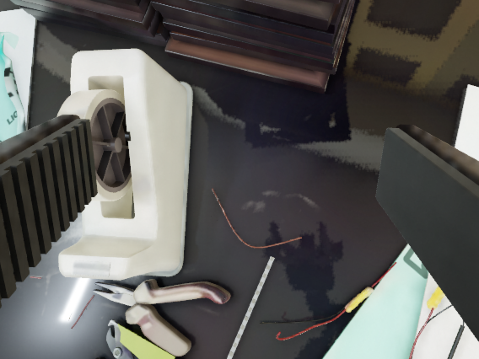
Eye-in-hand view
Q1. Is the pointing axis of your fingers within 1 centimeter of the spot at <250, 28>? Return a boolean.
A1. false

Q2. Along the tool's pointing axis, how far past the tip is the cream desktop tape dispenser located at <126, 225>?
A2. 18.3 centimeters

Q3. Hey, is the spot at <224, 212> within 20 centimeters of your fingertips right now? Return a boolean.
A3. false

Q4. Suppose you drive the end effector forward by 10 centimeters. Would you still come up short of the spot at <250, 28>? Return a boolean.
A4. true

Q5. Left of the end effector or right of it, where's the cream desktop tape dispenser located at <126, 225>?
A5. left

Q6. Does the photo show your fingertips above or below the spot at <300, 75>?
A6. below

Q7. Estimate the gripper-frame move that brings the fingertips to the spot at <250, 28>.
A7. 0.5 centimeters to the right, 2.6 centimeters up, 25.2 centimeters forward

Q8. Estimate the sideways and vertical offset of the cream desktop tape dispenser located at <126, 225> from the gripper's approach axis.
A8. 10.1 centimeters to the left, 13.2 centimeters down

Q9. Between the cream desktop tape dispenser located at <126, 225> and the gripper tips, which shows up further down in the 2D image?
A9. the cream desktop tape dispenser located at <126, 225>

